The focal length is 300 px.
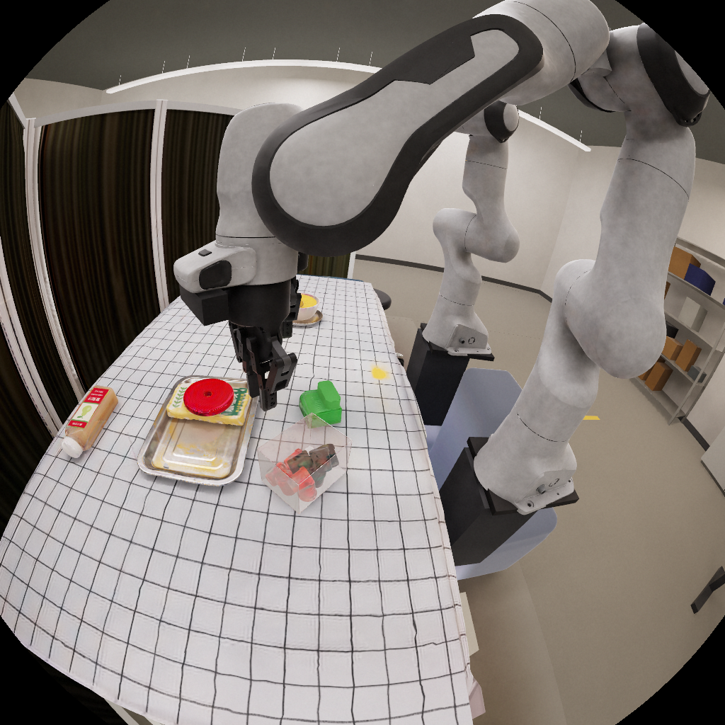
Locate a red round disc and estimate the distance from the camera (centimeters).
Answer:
(219, 389), 52.1 centimeters

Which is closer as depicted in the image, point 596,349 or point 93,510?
point 596,349

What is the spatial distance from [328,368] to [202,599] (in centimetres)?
53.6

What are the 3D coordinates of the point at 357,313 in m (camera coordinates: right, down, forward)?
(-0.017, -0.161, 0.986)

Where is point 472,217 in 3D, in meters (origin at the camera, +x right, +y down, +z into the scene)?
(0.283, -0.373, 0.689)

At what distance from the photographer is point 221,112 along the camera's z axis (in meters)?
0.877

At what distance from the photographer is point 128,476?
359mm

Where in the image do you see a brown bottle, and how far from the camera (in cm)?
[81,424], 36.5 cm

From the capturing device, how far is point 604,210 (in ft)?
0.835

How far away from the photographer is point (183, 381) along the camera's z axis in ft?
1.812

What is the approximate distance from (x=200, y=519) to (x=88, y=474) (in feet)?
0.754

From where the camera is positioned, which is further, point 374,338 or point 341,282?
point 341,282

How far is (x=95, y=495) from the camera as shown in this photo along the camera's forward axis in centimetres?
30.9

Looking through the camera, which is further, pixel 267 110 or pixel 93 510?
pixel 93 510

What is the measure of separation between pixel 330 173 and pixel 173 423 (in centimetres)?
51.3

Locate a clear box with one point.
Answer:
(297, 455)

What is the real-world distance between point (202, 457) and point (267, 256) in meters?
0.349

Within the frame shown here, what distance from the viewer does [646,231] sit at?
8.16 inches

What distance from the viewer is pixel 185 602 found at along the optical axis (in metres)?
0.240

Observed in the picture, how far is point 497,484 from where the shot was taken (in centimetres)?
44.3

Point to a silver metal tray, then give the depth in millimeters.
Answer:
[195,455], 430 millimeters
